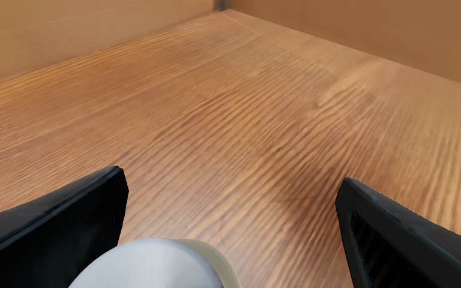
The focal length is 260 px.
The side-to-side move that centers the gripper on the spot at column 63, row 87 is 24.6 centimetres left.
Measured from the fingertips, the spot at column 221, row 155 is 19.6 centimetres away.
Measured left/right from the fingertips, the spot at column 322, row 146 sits 11.2 centimetres right.
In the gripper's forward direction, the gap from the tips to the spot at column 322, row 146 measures 19.1 centimetres.
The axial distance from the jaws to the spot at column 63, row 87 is 27.8 centimetres.
